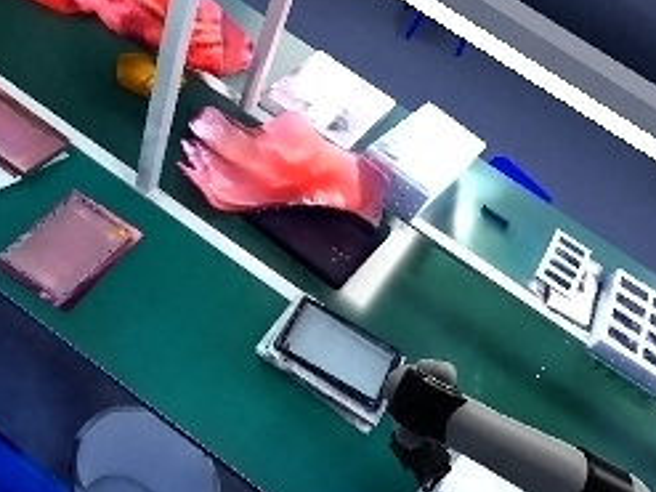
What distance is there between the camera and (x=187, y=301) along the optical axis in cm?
147.5

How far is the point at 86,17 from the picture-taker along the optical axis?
6.445ft

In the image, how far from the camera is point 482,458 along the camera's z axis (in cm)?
84.4

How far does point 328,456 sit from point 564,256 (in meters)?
0.987

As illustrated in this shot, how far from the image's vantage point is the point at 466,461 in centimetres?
141.2

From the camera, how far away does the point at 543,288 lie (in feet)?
6.358

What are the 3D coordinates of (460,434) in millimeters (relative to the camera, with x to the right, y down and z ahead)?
(157, 231, 842)

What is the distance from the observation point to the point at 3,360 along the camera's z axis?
2.000m

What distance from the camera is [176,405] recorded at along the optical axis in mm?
1312

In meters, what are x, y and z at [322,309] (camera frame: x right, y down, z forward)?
(-0.017, 0.145, 1.522)

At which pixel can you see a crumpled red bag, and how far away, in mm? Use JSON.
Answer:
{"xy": [250, 174], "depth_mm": 1706}

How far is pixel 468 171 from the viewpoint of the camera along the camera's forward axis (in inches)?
84.95

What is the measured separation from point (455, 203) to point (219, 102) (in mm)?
730

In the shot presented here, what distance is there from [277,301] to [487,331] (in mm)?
550

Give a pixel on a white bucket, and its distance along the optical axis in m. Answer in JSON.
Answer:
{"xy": [120, 466], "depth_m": 1.877}
